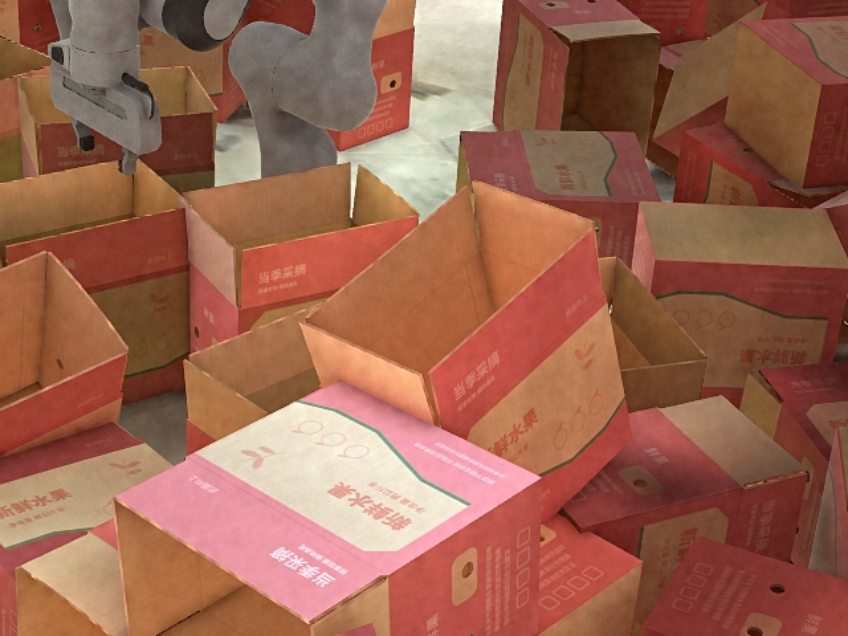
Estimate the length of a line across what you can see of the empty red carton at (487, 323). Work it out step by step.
Physical size: about 31.6 cm
Edges: (378, 257), (628, 409)
Apparent size = sqrt((628 - 378)^2 + (409 - 257)^2) = 293 px
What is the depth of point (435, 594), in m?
1.573
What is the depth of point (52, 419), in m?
2.072
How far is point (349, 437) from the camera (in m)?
1.696
